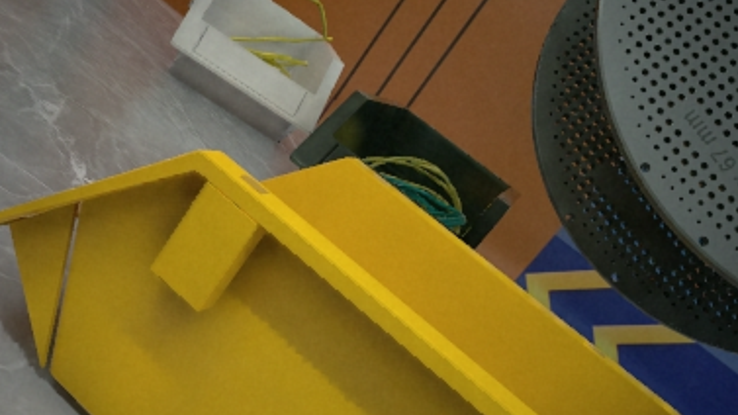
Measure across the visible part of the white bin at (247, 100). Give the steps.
Real size ≈ 12.1 cm
Edge pixels: (186, 14), (324, 103)
Apparent size = sqrt((324 - 186)^2 + (103 - 14)^2) = 164 px
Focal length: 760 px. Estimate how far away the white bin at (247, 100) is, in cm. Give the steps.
Depth = focal length * real size / apparent size = 760 * 12.1 / 164 = 56.1 cm
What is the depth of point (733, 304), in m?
0.309
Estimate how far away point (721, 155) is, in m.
0.254
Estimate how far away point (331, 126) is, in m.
0.474
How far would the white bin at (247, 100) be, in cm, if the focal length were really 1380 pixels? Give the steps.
Depth = focal length * real size / apparent size = 1380 * 12.1 / 164 = 101.8 cm
